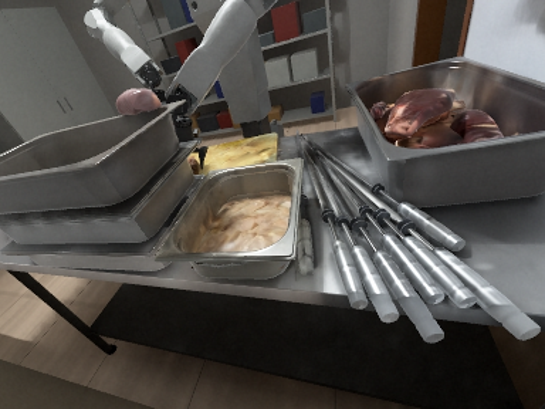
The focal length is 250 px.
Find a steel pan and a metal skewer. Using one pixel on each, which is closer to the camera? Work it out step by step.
Steel pan: at (31, 166), depth ≈ 73.9 cm
Metal skewer: at (486, 297), depth ≈ 33.5 cm
Depths: 33.5 < 73.9
Closer to the camera: metal skewer
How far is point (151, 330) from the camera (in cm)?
113.3
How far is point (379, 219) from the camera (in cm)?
50.5
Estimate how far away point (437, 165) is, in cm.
44.4
